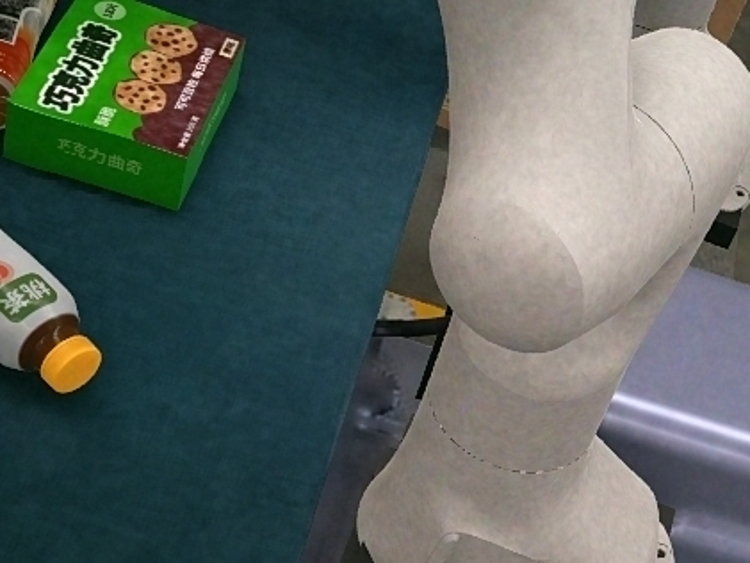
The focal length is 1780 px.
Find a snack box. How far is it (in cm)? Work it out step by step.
Location: (100, 120)
Opposite edges: (30, 66), (217, 128)
Size in pixels = sqrt((217 - 30)^2 + (128 - 66)^2) = 197 px
Real size: about 14.7 cm
Distance = focal length * real size / size in pixels = 1780 * 14.7 / 197 = 132.8 cm
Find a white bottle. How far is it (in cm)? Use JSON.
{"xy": [15, 335], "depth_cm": 117.6}
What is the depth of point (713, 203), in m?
1.00
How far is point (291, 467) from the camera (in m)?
1.24
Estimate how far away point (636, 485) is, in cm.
119.5
